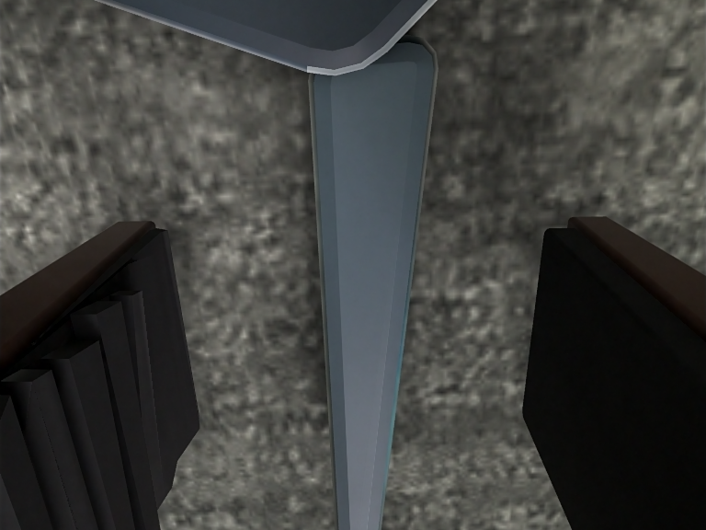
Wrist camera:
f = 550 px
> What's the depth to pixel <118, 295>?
4.6 cm
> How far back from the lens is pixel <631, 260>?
4.9 cm
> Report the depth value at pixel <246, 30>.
4.4 cm
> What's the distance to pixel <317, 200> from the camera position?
5.2 cm
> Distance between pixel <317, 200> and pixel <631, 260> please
2.9 cm
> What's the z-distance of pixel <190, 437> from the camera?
6.7 cm
